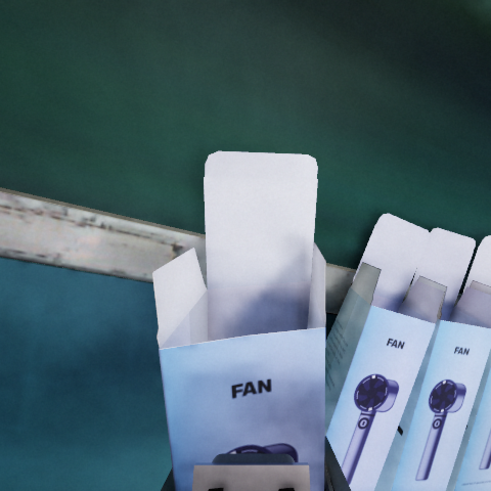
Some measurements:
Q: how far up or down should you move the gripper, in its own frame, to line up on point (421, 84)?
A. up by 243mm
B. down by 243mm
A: A. up by 243mm
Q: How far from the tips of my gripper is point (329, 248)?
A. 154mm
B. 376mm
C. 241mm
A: A. 154mm
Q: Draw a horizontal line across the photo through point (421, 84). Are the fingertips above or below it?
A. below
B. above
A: A. below
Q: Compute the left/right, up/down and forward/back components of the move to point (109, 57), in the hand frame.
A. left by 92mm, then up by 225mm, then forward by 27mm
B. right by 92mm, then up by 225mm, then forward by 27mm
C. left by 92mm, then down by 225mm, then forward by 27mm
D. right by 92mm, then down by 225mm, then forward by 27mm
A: A. left by 92mm, then up by 225mm, then forward by 27mm
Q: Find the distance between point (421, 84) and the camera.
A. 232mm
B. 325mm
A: A. 232mm
